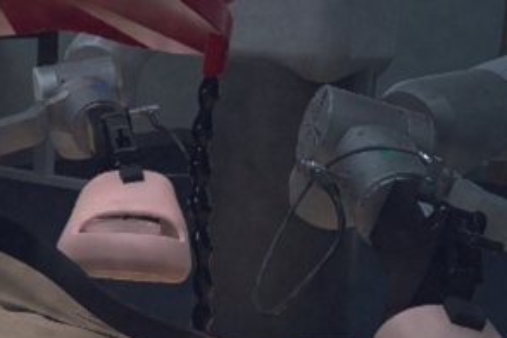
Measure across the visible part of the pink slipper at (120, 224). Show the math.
Actual size ≈ 9.6 cm
Endpoints: (69, 221), (186, 228)
Apparent size = √((186 - 69)² + (228 - 221)²) = 117 px
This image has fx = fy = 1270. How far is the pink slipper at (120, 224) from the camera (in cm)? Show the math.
Distance from the camera = focal length × actual size / apparent size = 1270 × 9.6 / 117 = 104.2 cm
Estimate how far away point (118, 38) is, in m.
0.874
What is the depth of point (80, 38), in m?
1.337
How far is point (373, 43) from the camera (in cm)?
122.1
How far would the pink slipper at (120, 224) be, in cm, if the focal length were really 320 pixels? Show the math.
Distance from the camera = focal length × actual size / apparent size = 320 × 9.6 / 117 = 26.3 cm
